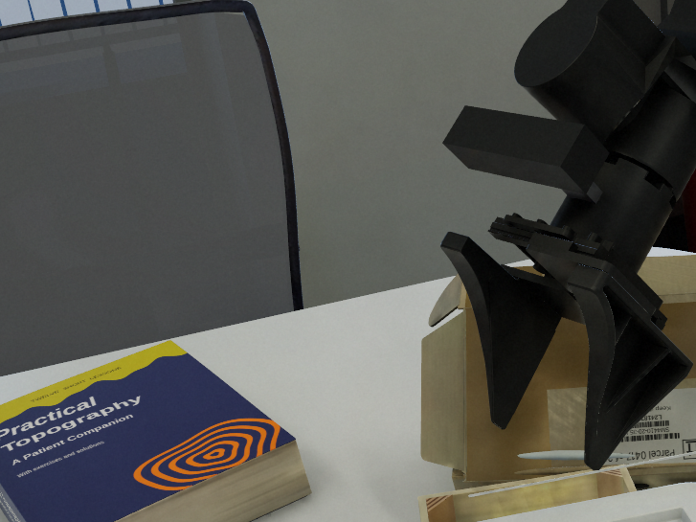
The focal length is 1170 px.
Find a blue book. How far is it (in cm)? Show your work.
Location: (133, 436)
Endpoints: (6, 517), (253, 405)
Span in pixels = √((253 − 6)² + (517 − 405)²) = 271 px
True span ≈ 18.9 cm
Distance from the camera = focal length × true span ÷ span in pixels = 1170 × 18.9 ÷ 271 = 81.6 cm
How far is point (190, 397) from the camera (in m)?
0.91
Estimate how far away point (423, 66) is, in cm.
240.3
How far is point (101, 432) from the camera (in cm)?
87.4
